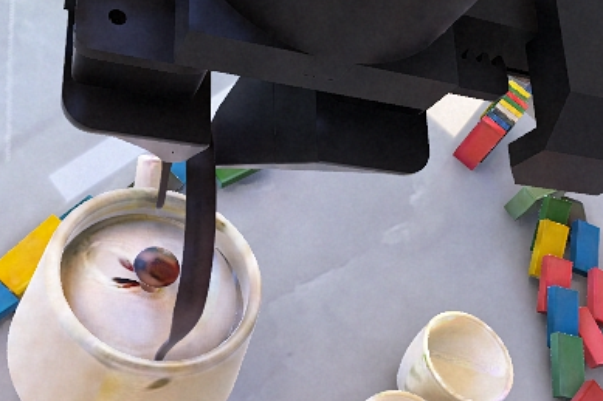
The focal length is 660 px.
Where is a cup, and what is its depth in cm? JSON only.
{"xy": [472, 378], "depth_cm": 39.9}
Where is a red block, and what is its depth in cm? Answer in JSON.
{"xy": [555, 276], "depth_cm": 48.4}
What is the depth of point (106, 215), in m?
0.27
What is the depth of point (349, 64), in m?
0.11
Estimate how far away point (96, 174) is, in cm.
41.0
